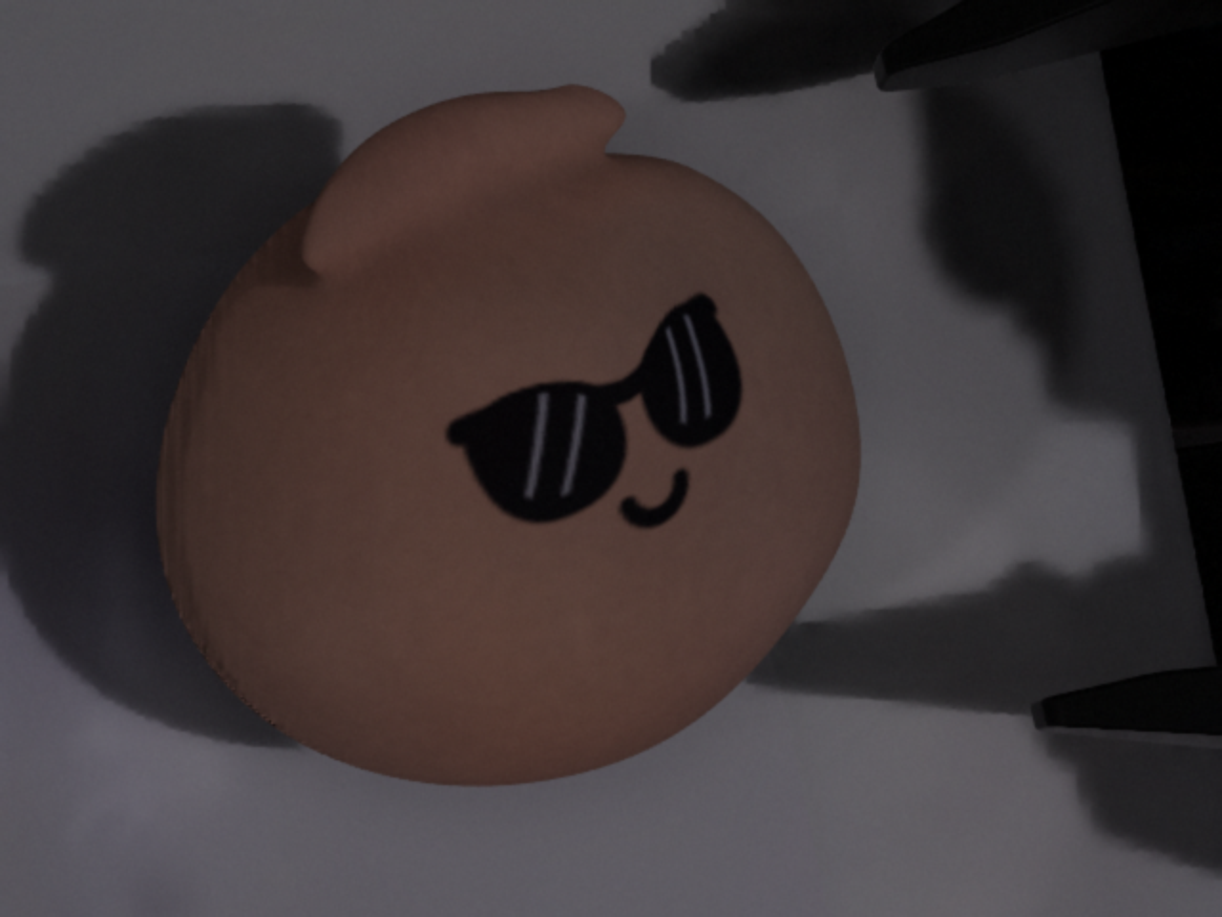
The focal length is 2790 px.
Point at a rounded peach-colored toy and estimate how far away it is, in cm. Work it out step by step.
Pixel: (426, 526)
Edge pixels: (285, 735), (723, 187)
Size in the image = sqrt((723 - 285)^2 + (735 - 187)^2) = 702 px
Actual size: about 8.8 cm
Depth = focal length * actual size / size in the image = 2790 * 8.8 / 702 = 35.0 cm
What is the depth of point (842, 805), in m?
0.423
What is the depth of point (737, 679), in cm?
35.9
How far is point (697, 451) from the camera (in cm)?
33.6
